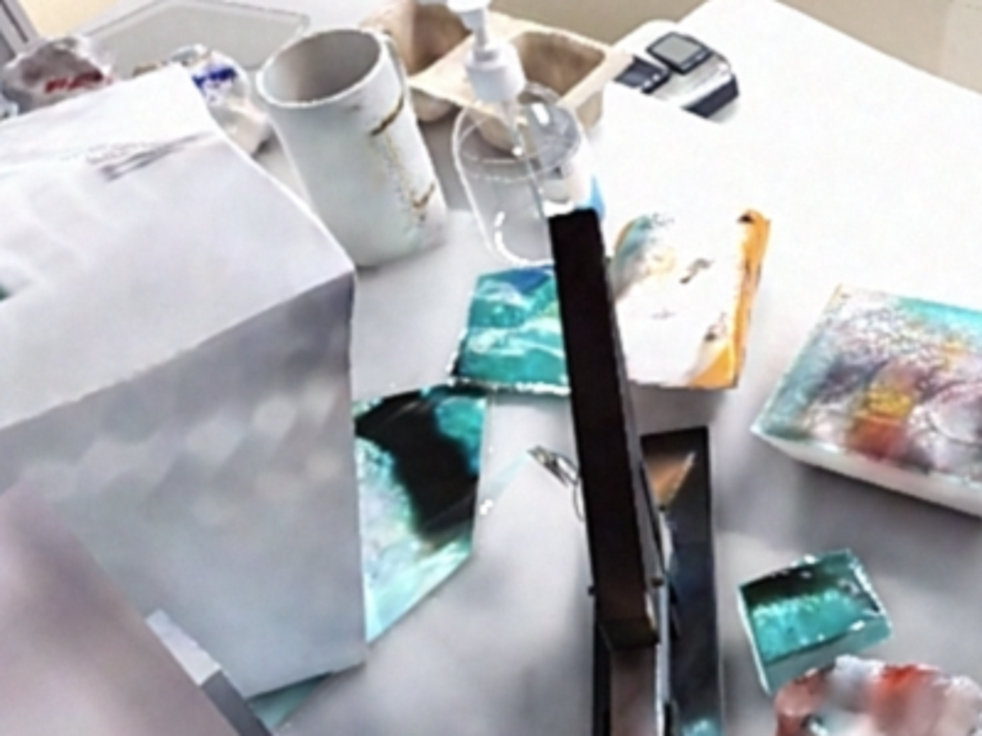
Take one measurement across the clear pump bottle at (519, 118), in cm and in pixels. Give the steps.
Physical span ≈ 6.9 cm
Edge pixels: (453, 139), (567, 104)
Span in the image = √((567 - 453)² + (139 - 104)²) = 119 px
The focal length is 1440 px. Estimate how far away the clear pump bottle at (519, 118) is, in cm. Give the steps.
Distance from the camera = focal length · physical span / span in the image = 1440 · 6.9 / 119 = 83.5 cm
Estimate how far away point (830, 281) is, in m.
0.818
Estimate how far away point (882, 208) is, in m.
0.852
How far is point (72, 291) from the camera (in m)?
0.610
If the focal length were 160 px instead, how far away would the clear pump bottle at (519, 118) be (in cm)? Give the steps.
Distance from the camera = focal length · physical span / span in the image = 160 · 6.9 / 119 = 9.3 cm
